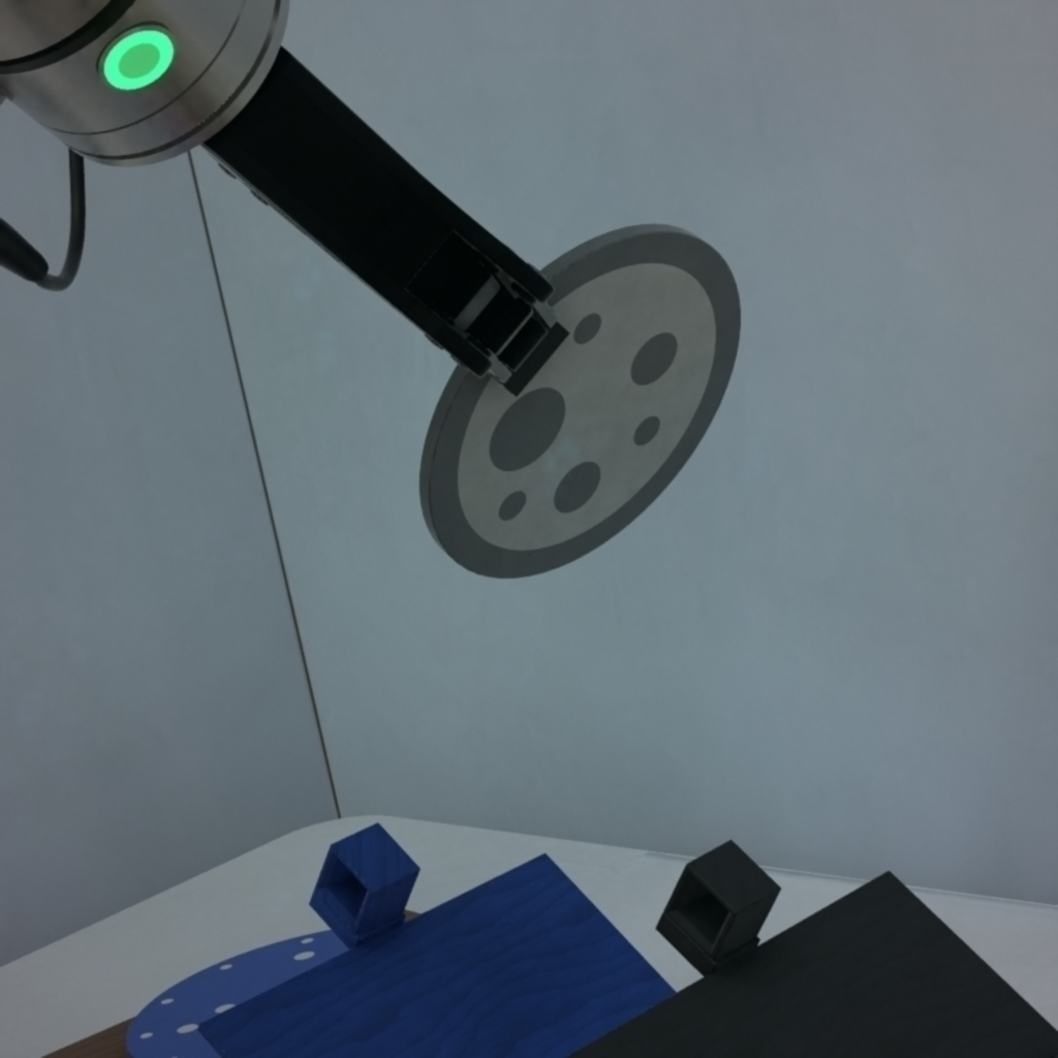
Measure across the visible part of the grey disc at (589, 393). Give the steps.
True span ~ 9.2 cm
Edges: (448, 554), (717, 250)
Span in pixels = sqrt((717 - 448)**2 + (554 - 250)**2) = 406 px
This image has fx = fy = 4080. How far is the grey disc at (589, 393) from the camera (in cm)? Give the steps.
Distance = focal length * true span / span in pixels = 4080 * 9.2 / 406 = 92.5 cm
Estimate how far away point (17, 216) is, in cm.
134.5
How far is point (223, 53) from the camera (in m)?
0.746
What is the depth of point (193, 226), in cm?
139.3
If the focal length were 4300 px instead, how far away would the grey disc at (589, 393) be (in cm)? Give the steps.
Distance = focal length * true span / span in pixels = 4300 * 9.2 / 406 = 97.4 cm
